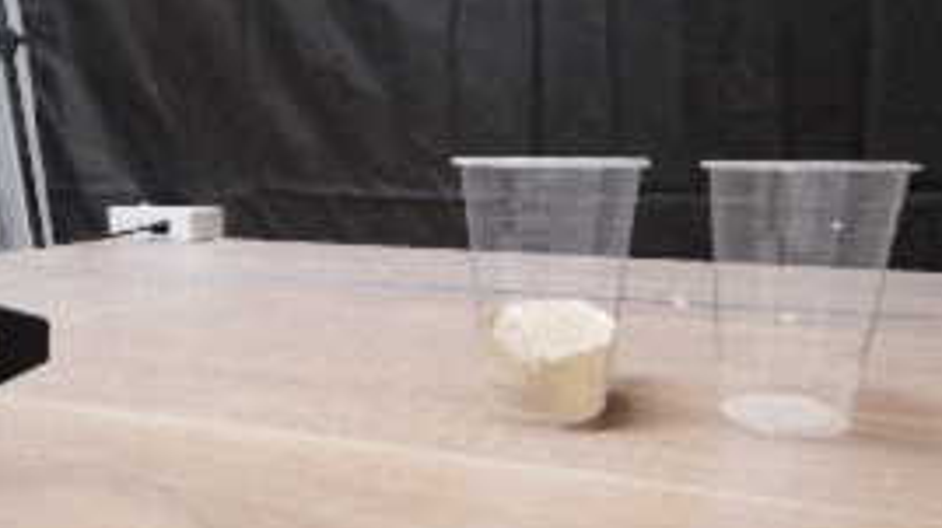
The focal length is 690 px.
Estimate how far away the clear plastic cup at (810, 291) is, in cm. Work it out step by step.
True size ≈ 12.6 cm
Opposite edges: (810, 160), (810, 437)
Size in pixels = 437 - 160 = 277 px
Distance = focal length * true size / size in pixels = 690 * 12.6 / 277 = 31.4 cm
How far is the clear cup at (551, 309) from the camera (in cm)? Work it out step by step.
True size ≈ 12.4 cm
Opposite edges: (551, 158), (551, 423)
Size in pixels = 423 - 158 = 265 px
Distance = focal length * true size / size in pixels = 690 * 12.4 / 265 = 32.3 cm
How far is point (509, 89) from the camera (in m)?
0.89
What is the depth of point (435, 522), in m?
0.24
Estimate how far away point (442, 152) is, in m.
0.93
